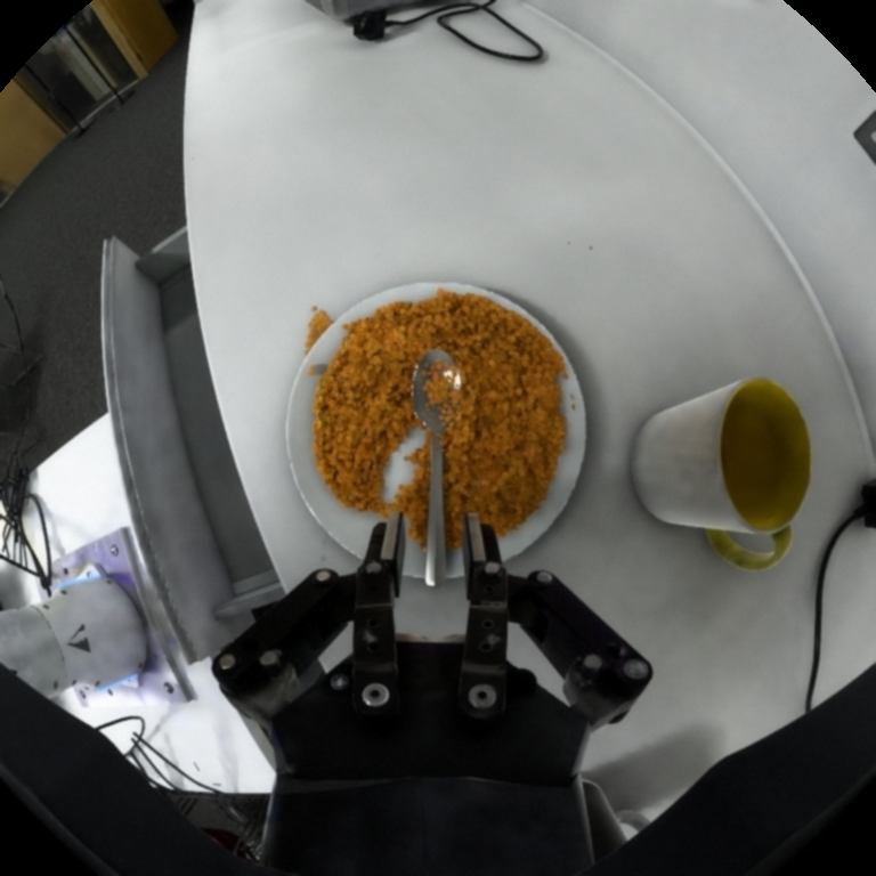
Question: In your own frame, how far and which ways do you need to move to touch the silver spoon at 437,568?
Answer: Right 0.2 cm, down 4.5 cm, forward 2.1 cm.

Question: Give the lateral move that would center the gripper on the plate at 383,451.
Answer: Left 3.2 cm.

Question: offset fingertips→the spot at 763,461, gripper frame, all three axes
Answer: Right 21.3 cm, up 2.3 cm, forward 1.7 cm.

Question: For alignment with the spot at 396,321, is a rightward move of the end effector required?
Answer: No.

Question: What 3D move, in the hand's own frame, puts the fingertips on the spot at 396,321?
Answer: Left 2.5 cm, up 8.7 cm, forward 10.3 cm.

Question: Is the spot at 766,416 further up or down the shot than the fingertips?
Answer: Up.

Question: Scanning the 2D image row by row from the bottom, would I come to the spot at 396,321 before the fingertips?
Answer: No.

